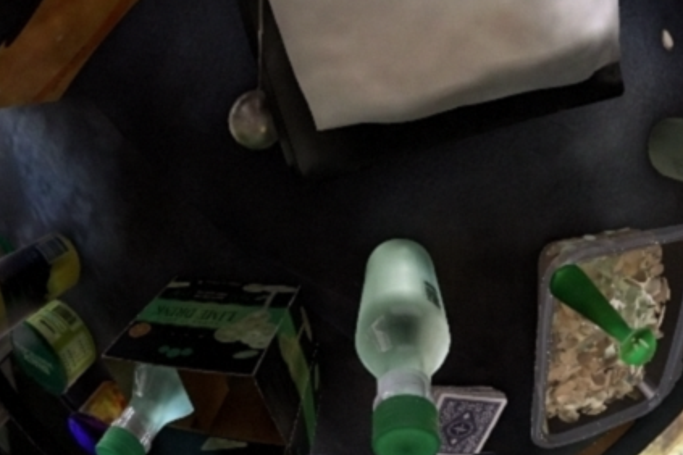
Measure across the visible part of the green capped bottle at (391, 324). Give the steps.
Actual size ≈ 4.4 cm
Edge pixels: (357, 326), (446, 321)
Apparent size = sqrt((446 - 357)^2 + (326 - 321)^2) = 89 px
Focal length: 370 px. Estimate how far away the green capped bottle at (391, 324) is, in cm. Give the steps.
Distance = focal length * actual size / apparent size = 370 * 4.4 / 89 = 18.3 cm
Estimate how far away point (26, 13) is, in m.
0.124
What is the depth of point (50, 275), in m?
0.229
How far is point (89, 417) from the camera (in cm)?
25.6
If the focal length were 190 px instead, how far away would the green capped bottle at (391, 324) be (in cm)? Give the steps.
Distance = focal length * actual size / apparent size = 190 * 4.4 / 89 = 9.4 cm
